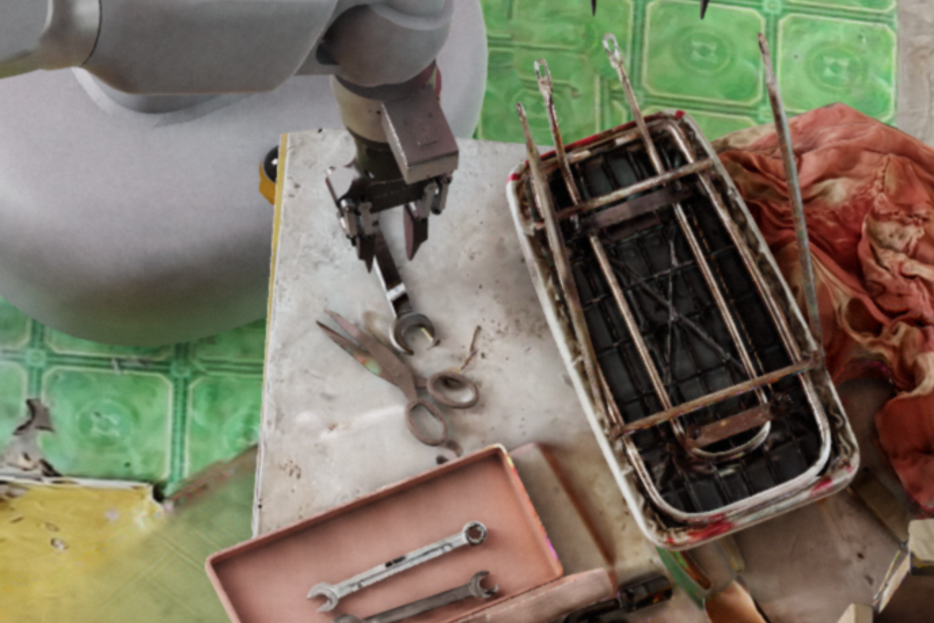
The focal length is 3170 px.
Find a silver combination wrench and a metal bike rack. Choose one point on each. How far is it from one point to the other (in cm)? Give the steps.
Silver combination wrench: at (437, 549), depth ~ 236.4 cm
Metal bike rack: at (690, 282), depth ~ 242.9 cm
Gap across the image ~ 27.5 cm
Depth gap = 242.9 - 236.4 = 6.5 cm
Straight-line distance = sqrt(gap across the image**2 + depth gap**2) = sqrt(27.5**2 + 6.5**2) = 28.3 cm
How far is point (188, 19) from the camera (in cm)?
204.2
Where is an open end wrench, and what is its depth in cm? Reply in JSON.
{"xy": [402, 310], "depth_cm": 244.2}
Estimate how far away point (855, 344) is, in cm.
242.6
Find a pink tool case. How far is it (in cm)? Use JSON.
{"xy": [287, 554], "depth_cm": 235.6}
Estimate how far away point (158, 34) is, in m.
2.041
